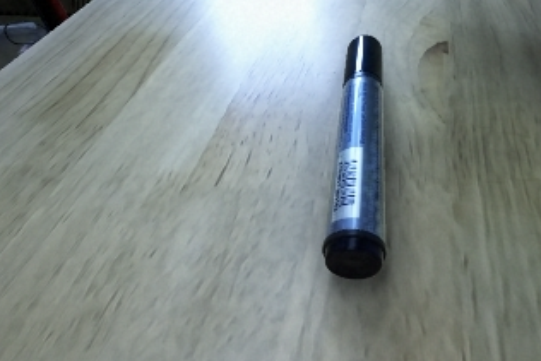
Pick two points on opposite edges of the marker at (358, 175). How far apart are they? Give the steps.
Actual size ≈ 1.7 cm
Opposite edges: (332, 175), (384, 175)
Apparent size = 384 − 332 = 52 px
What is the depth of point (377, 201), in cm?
12.3
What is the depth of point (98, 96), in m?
0.198
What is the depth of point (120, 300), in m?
0.123
